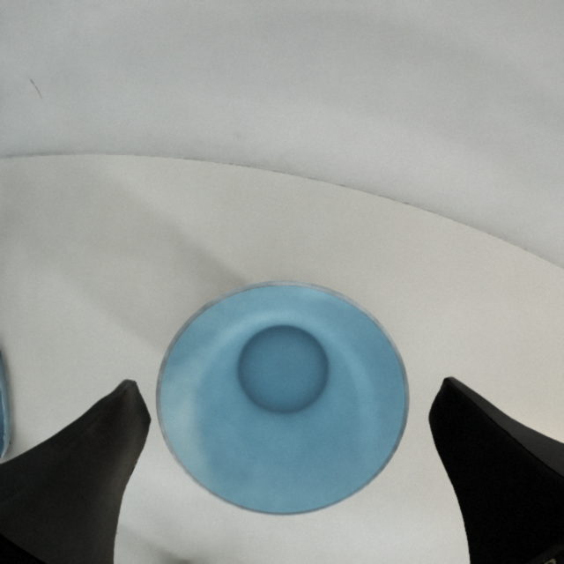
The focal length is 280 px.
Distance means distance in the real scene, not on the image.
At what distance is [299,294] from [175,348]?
0.136 feet

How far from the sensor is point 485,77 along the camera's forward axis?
62 millimetres

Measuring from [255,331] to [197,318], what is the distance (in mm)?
73

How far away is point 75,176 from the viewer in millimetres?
177

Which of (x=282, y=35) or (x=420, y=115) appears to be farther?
(x=420, y=115)

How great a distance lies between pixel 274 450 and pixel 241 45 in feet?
0.557

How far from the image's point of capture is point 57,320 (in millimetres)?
157

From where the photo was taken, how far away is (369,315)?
0.075 metres

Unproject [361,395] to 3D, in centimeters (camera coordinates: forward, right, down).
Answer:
(10.3, 3.3, 4.6)

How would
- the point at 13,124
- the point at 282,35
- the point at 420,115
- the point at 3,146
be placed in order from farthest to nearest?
the point at 3,146 → the point at 13,124 → the point at 420,115 → the point at 282,35

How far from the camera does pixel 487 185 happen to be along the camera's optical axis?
0.121 m

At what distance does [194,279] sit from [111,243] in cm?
7.1

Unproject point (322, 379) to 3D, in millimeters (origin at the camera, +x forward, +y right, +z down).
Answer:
(149, 23, 55)

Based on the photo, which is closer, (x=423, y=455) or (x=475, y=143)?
(x=475, y=143)

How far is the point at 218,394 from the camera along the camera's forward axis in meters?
0.118

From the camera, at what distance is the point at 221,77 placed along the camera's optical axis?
100 millimetres

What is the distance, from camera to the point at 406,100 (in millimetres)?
90
